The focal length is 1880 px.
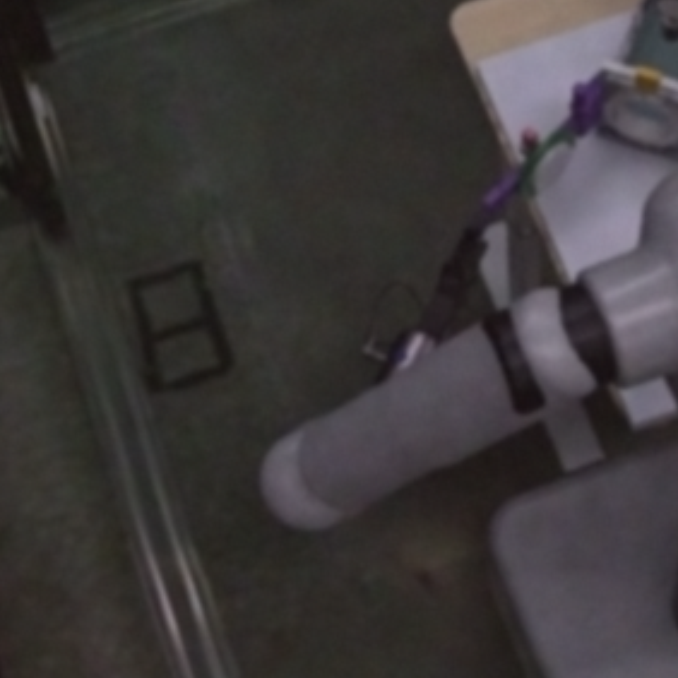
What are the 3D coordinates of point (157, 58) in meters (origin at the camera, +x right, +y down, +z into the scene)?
(-0.294, -0.454, 3.052)

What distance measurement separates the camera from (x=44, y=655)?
2631 millimetres

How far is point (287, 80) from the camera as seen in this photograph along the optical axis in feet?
9.851

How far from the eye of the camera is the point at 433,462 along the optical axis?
1.524 metres

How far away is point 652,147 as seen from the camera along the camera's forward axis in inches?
84.14

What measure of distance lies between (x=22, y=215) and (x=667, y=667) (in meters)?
1.270

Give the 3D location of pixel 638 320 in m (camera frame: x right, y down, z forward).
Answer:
(0.225, -0.013, 1.405)

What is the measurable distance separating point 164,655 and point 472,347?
127.9 cm

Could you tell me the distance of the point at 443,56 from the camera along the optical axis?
2.987 meters

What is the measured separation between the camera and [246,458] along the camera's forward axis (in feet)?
8.936

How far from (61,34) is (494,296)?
0.859m

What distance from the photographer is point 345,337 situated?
2789mm

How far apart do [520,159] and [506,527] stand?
48.0 cm

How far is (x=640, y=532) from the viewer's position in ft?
7.646

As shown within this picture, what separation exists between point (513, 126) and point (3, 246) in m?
1.043

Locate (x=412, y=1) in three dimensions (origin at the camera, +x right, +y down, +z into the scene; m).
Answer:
(0.119, -0.548, 3.041)

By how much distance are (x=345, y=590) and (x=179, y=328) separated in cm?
48.9

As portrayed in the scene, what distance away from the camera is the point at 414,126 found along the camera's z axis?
2.936 metres
